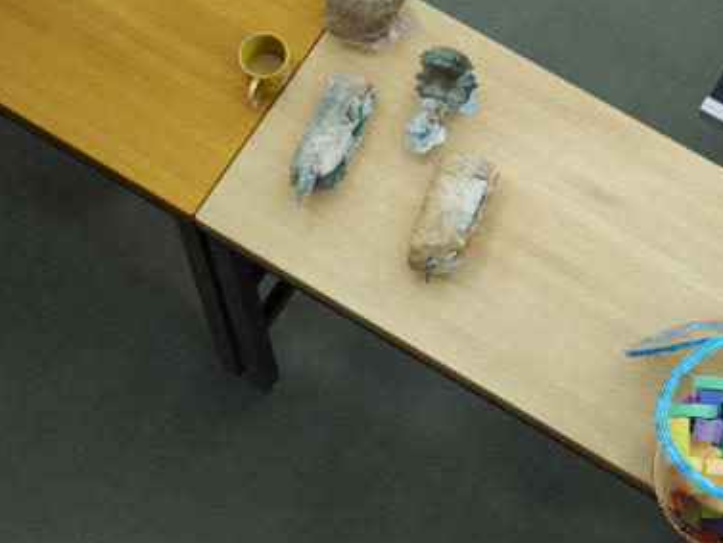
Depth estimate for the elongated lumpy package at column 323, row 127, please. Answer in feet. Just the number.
14.3
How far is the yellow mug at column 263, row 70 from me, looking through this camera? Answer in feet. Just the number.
14.7
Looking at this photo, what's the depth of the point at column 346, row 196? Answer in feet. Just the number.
14.4
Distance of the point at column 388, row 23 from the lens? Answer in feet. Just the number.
14.5
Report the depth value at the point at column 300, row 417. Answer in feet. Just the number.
17.4
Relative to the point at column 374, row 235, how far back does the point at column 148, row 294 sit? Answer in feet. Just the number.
3.4
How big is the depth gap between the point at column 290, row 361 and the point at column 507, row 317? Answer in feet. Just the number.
3.4
